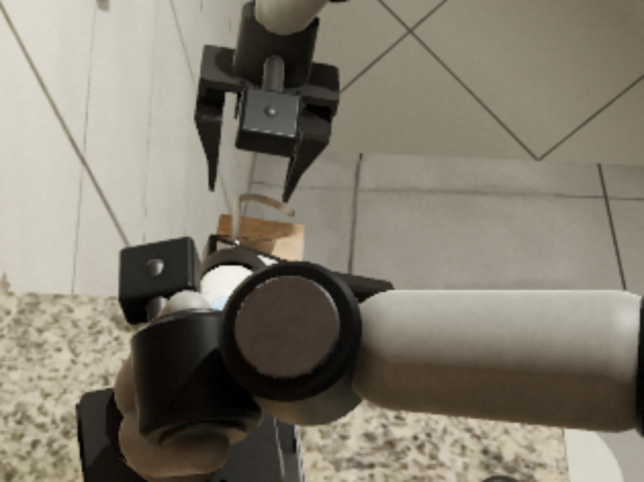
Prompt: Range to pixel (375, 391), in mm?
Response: 727 millimetres

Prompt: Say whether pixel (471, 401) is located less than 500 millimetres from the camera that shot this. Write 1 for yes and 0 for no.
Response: 0

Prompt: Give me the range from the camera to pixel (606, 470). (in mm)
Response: 1897 millimetres

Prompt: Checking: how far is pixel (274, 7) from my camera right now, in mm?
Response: 1180 millimetres

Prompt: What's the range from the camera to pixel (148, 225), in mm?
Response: 2045 millimetres

